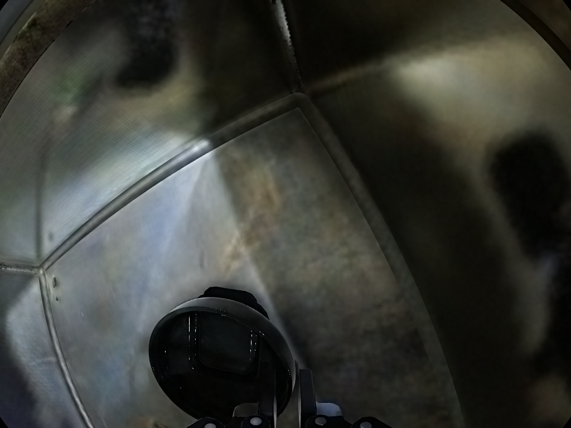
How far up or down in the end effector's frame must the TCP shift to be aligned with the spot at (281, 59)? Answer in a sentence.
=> In gripper coordinates, the vertical correction needed to align with the spot at (281, 59) is 19.5 cm up.
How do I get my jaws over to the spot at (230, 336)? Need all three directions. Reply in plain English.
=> To get to the spot at (230, 336): 3.6 cm left, 1.9 cm up and 2.1 cm forward.
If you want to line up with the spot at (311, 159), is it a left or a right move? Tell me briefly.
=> Easy: right.
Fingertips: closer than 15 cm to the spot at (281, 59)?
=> No.
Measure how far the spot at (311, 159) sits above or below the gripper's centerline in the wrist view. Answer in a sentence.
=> You need 13.3 cm up.
